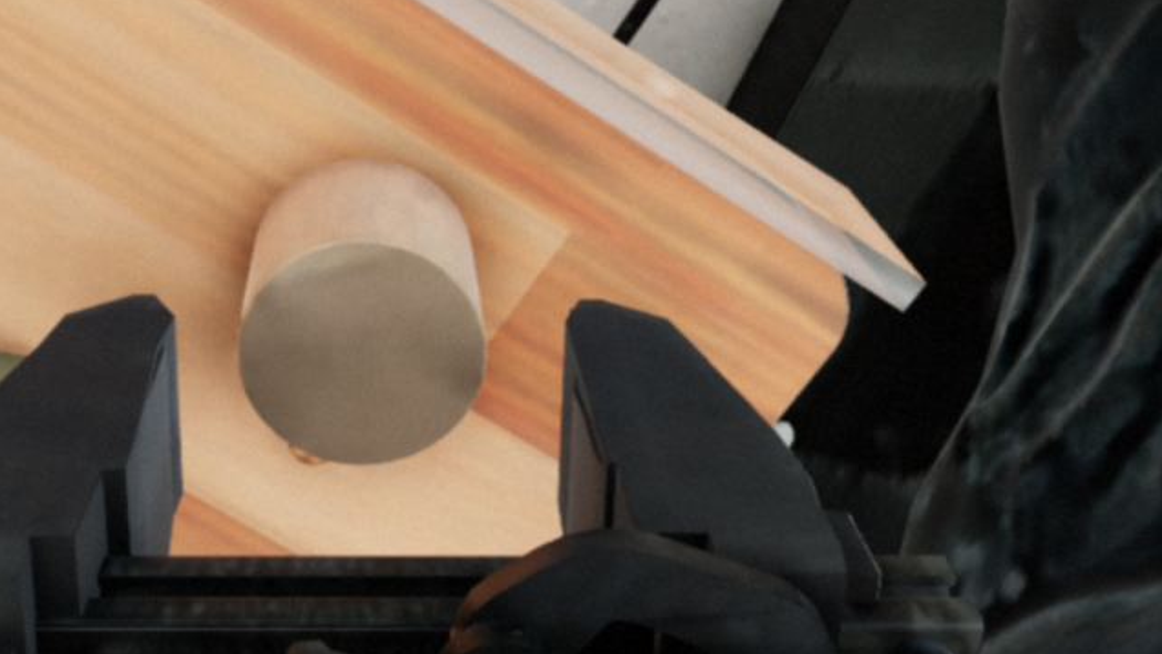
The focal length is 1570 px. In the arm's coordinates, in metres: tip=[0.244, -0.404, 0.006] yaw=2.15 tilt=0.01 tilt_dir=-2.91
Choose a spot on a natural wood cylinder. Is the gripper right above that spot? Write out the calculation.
Natural wood cylinder: at (366, 380)
Where the gripper would land: (367, 359)
Error right in the picture: about 0.000 m
Error up in the picture: about -0.002 m
Picture right, in the arm's axes = (cos(yaw), sin(yaw)) = (cos(2.15), sin(2.15)) = (-0.547, 0.837)
Picture up, in the arm's axes = (-sin(yaw), cos(yaw)) = (-0.837, -0.547)
Move = error right * picture right + error up * picture up = 0.000 * (-0.547, 0.837) + (-0.002) * (-0.837, -0.547) = (0.002, 0.001) m
Goal = tip + move = (0.244, -0.404) + (0.002, 0.001) = (0.246, -0.403) m
Distance to move = sqrt(0.002^2 + 0.001^2) = 0.002 m
Lined up (within 0.02 m)? 0.002 < 0.02, so yes
